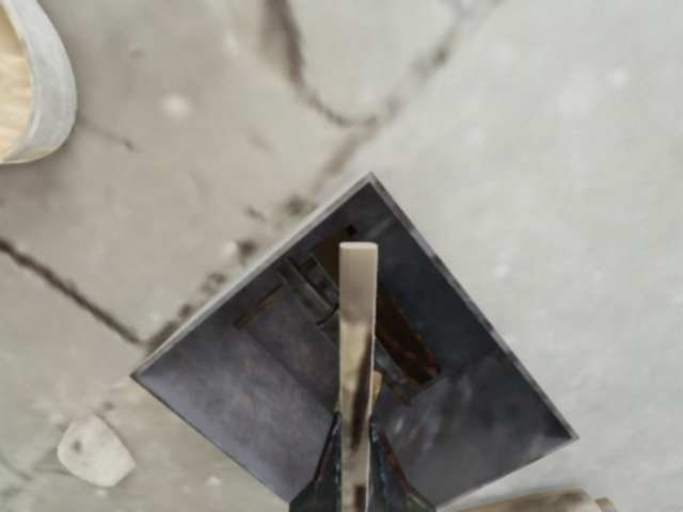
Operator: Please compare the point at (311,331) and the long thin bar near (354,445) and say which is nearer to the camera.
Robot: The long thin bar near (354,445), it seems.
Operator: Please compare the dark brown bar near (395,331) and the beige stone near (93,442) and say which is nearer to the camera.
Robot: The dark brown bar, it seems.
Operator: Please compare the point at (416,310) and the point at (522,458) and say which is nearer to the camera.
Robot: The point at (522,458), it seems.
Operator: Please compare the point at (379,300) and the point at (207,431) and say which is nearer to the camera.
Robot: The point at (207,431), it seems.
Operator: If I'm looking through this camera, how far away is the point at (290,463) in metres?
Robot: 0.130 meters from the camera.
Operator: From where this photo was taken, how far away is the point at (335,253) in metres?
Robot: The point at (335,253) sits about 0.129 meters away.
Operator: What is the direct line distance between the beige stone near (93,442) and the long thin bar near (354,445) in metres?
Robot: About 0.184 meters apart.
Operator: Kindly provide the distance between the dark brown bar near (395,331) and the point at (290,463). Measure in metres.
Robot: Approximately 0.078 meters.
